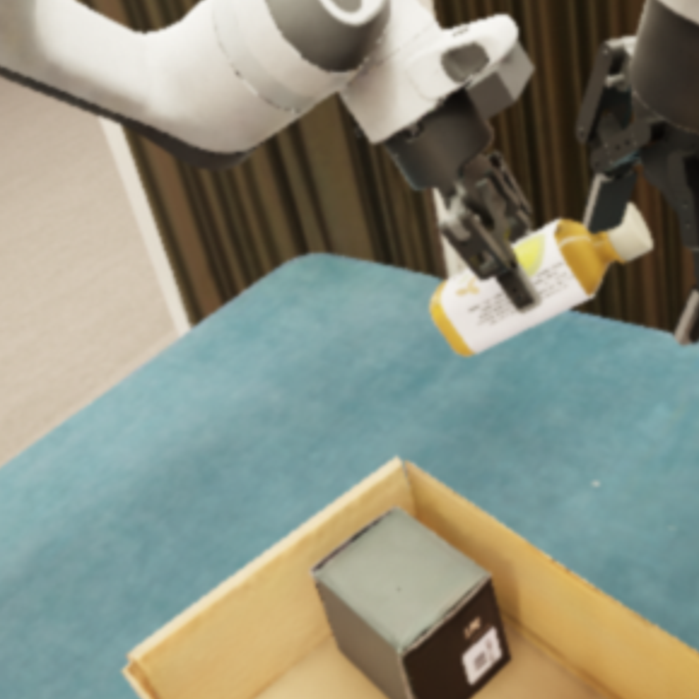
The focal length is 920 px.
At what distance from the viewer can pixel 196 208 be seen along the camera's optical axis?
1.466 m

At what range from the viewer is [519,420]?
91.1cm

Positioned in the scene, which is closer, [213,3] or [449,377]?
[213,3]

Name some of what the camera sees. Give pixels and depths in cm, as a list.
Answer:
- black box (406, 611): 62.8 cm
- amber drink bottle (562, 285): 70.4 cm

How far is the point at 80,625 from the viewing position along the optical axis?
82.9 cm

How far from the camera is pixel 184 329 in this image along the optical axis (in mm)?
1566

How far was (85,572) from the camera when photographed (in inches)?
34.76

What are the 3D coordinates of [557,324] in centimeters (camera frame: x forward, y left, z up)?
(102.7, -23.4, 2.8)

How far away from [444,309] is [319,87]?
0.226 meters

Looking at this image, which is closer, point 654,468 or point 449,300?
point 449,300

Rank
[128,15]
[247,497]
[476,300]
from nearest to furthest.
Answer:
[476,300] → [247,497] → [128,15]

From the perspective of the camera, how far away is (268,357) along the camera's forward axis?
1.109m

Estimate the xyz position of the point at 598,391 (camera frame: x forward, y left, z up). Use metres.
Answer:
(0.918, -0.251, -0.042)

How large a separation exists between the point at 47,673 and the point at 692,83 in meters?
0.698

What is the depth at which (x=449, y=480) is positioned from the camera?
2.840 feet

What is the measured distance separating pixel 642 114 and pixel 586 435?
1.602 ft

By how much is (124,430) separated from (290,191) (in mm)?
567

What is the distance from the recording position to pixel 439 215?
1.550 m
